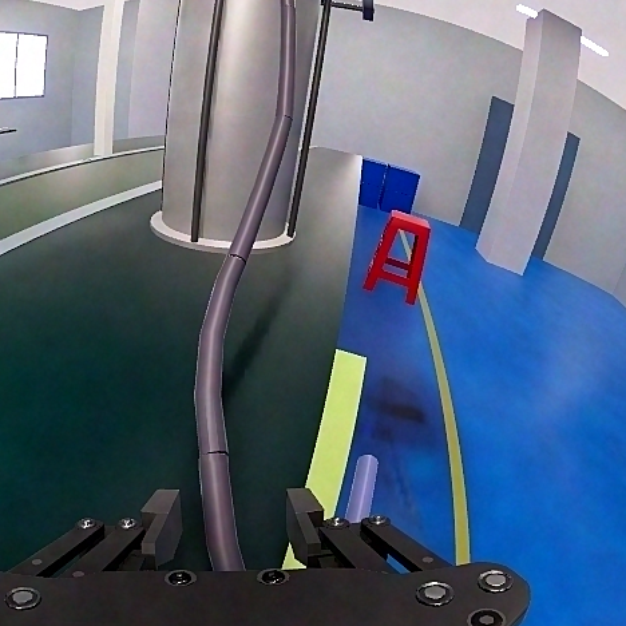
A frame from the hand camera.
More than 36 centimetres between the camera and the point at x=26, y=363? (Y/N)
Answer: N
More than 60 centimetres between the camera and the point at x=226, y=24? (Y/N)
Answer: N
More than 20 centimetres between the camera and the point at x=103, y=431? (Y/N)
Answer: N
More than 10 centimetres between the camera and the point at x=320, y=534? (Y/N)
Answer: N
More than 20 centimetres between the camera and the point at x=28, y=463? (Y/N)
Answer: N
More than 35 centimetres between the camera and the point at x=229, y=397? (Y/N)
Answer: N
